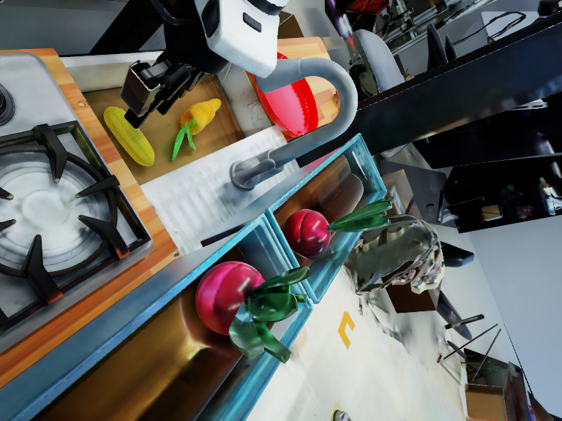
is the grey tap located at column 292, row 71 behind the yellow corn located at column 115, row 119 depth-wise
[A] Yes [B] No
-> [B]
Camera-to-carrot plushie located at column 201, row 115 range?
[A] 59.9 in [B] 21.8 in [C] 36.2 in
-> [B]
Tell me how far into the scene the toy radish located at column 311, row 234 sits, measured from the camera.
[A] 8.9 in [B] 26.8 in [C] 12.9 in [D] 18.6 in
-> [C]
